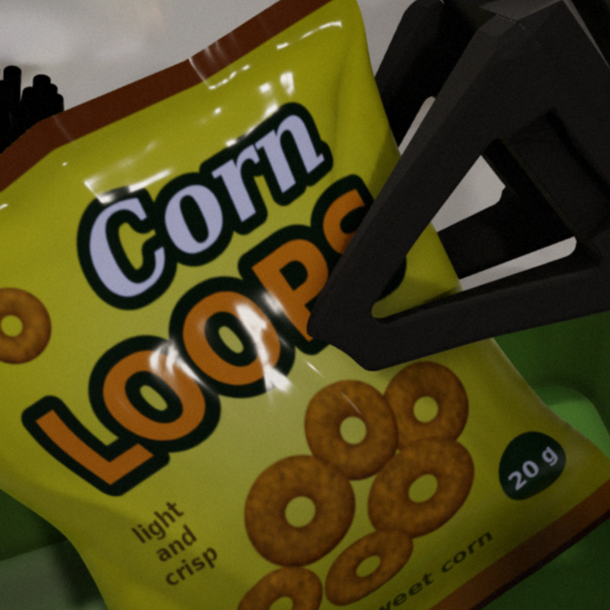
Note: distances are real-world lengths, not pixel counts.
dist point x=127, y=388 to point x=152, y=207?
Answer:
about 1.5 in
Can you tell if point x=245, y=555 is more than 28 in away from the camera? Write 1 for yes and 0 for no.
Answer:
0
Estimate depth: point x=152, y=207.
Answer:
about 14.5 in
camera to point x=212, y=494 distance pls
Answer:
about 14.4 in
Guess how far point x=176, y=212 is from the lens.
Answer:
about 14.5 in
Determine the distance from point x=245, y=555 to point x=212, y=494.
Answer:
about 0.6 in
